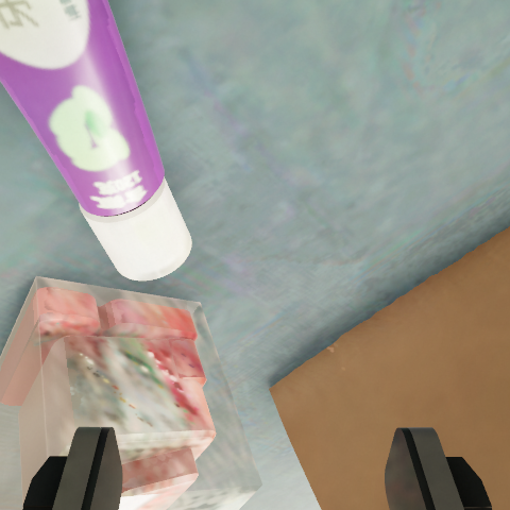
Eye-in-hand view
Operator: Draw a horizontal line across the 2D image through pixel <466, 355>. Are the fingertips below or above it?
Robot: below
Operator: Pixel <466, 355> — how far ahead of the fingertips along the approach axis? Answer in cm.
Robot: around 14.3 cm
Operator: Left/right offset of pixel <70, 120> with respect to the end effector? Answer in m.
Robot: 0.053 m to the left
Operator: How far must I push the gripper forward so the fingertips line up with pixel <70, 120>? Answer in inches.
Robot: around 3.5 in
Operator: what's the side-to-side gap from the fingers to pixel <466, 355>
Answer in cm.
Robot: 12.1 cm to the right
